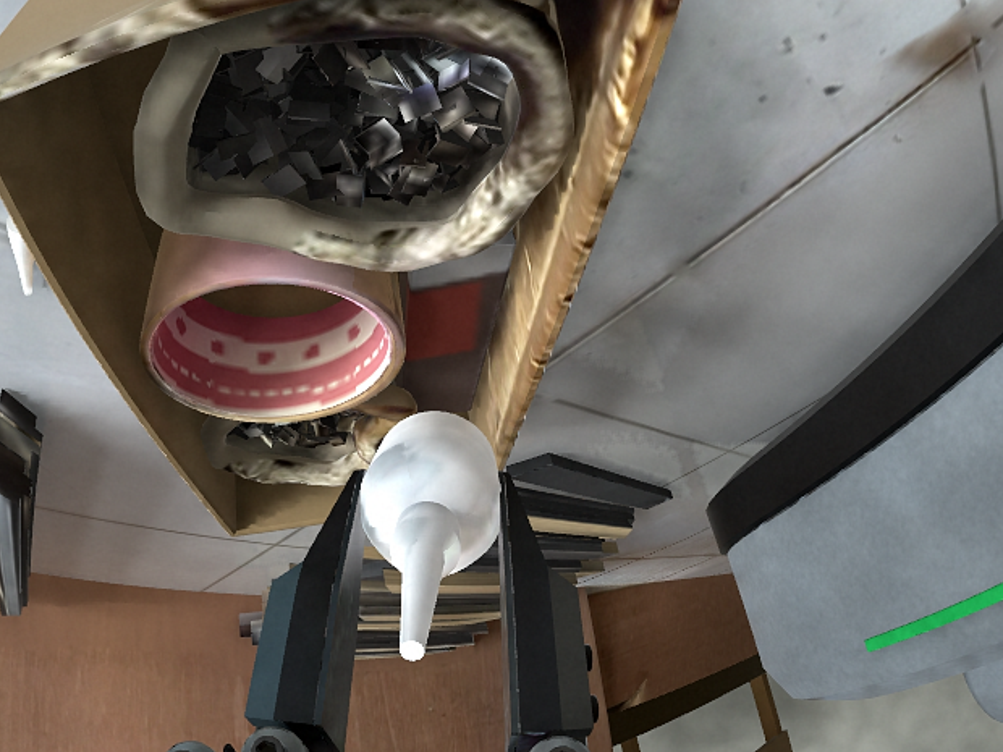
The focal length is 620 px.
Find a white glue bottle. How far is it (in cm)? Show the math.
Position in the image: (427, 471)
Edge pixels: (377, 548), (499, 512)
Apparent size = √((499 − 377)² + (548 − 512)²) = 127 px
Actual size ≈ 2.5 cm
Distance from the camera = focal length × actual size / apparent size = 620 × 2.5 / 127 = 12.2 cm
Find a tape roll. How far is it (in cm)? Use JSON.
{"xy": [177, 335], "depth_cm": 20.5}
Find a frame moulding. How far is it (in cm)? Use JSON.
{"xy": [576, 524], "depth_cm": 52.6}
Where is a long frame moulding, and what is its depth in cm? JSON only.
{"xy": [8, 578], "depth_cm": 34.3}
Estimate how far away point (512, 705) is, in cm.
8.2
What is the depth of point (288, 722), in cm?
7.8
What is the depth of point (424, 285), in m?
0.211
